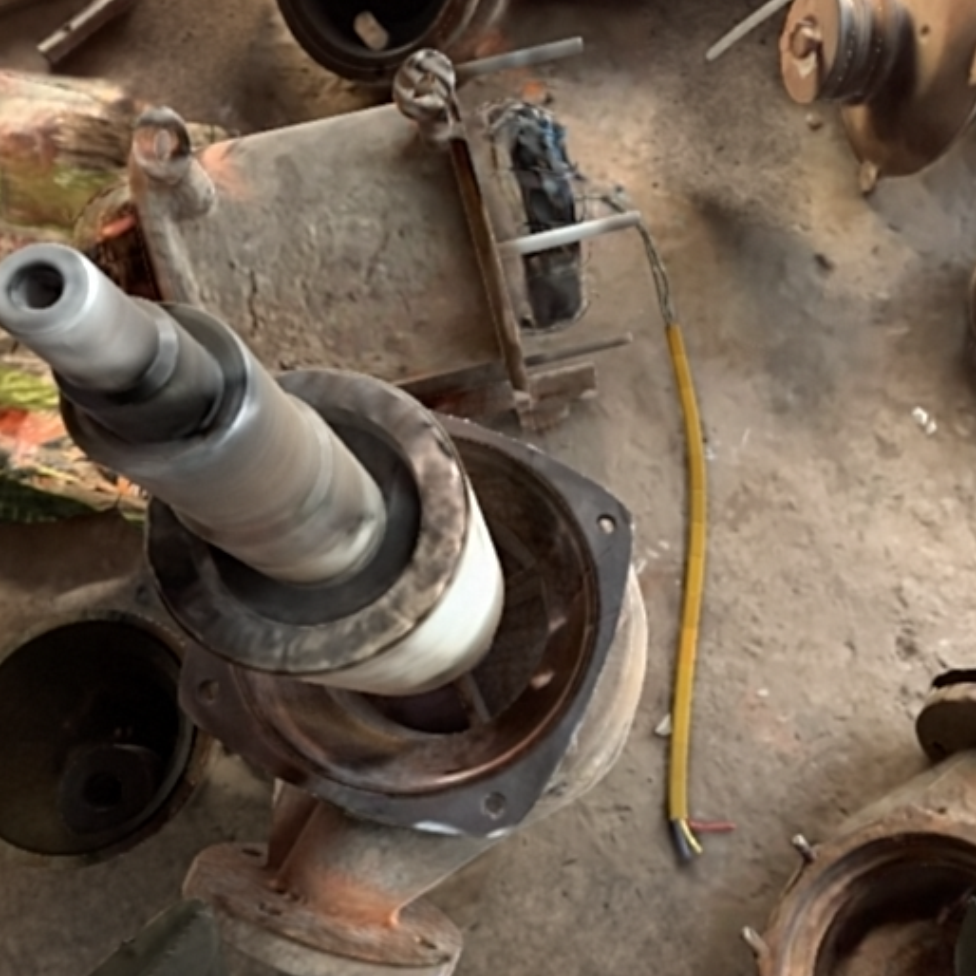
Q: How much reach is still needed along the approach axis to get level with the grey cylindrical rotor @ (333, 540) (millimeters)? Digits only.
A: 131
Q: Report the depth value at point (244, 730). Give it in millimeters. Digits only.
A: 407
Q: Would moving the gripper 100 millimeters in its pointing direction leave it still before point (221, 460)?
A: no
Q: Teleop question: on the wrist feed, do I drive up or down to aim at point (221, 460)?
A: up
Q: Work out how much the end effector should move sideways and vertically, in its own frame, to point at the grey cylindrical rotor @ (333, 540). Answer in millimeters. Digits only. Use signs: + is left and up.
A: (73, -12)
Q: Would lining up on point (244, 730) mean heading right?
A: no
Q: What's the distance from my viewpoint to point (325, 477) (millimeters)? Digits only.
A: 196
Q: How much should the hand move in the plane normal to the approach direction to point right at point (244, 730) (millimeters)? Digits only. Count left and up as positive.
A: (186, -189)
